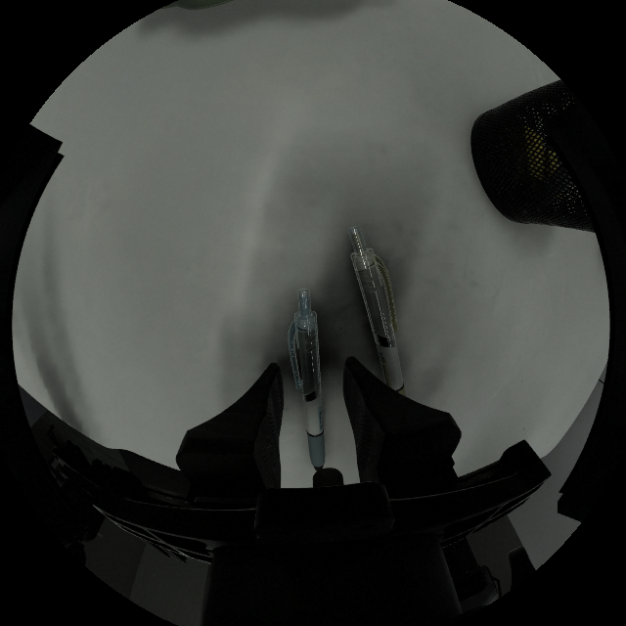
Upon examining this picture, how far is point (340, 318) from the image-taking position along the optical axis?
4.93 inches

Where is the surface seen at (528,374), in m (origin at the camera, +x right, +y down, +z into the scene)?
(0.208, 0.059, 0.153)

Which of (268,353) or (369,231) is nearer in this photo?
(369,231)

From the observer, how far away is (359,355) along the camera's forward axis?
13.4 cm

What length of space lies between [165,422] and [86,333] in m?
0.097

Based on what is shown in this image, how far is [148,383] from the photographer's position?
0.137 metres

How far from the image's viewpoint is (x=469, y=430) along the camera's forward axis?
0.170 metres

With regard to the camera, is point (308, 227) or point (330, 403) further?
point (330, 403)

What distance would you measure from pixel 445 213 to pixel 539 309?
128 mm

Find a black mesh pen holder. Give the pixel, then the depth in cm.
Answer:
(507, 195), 8.6 cm

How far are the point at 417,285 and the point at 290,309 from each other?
7.1 cm

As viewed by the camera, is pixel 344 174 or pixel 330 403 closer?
pixel 344 174

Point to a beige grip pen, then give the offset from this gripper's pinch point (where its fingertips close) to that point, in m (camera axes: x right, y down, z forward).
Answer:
(375, 301), offset (0.029, -0.038, -0.010)

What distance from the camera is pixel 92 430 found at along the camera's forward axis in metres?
0.163

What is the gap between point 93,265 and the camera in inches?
4.17

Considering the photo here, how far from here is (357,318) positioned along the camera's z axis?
0.125m

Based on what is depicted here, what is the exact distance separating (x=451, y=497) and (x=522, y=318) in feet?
0.557

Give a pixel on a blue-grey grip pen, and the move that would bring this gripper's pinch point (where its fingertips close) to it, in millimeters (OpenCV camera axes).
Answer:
(315,418), offset (1, 32, 14)

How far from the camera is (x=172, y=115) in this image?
0.265 feet

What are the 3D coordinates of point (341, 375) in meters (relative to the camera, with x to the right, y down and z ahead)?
(0.017, 0.037, 0.138)
